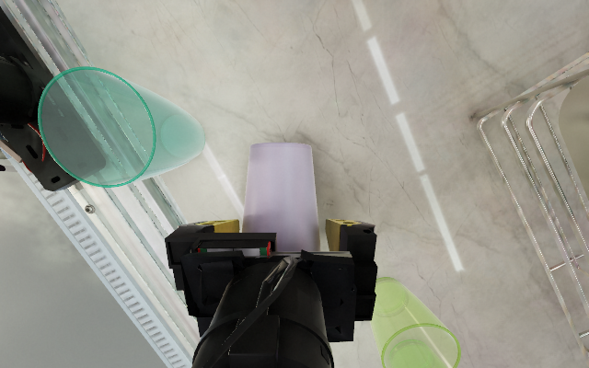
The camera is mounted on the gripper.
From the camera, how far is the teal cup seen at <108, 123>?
6.6 inches
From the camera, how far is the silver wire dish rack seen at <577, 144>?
4.6 inches
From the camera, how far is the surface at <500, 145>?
8.7 inches
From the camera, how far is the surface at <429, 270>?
9.9 inches
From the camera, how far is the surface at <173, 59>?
8.2 inches
